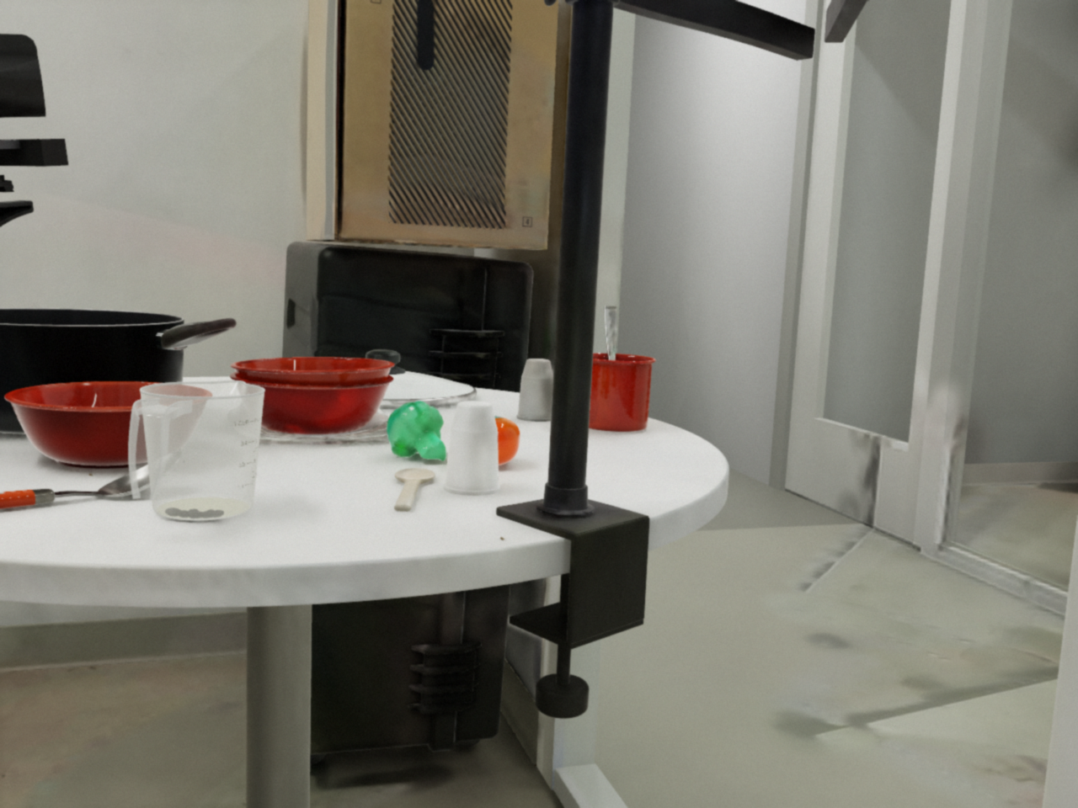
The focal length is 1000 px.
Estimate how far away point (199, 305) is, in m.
2.157
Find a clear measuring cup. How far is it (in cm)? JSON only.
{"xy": [216, 421], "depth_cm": 66.3}
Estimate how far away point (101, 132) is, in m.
2.051
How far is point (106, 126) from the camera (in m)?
2.052
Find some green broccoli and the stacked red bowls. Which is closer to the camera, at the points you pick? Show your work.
Green broccoli: at (410, 436), depth ~ 90.5 cm
Stacked red bowls: at (295, 366), depth ~ 108.6 cm
Depths: 90.5 < 108.6
Closer: green broccoli
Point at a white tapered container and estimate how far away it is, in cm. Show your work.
Location: (472, 437)
Opposite edges: (471, 400), (471, 495)
Size in pixels = 495 - 400 = 95 px
True size ~ 7.5 cm
Distance from the camera = focal length * true size / size in pixels = 1000 * 7.5 / 95 = 78.9 cm
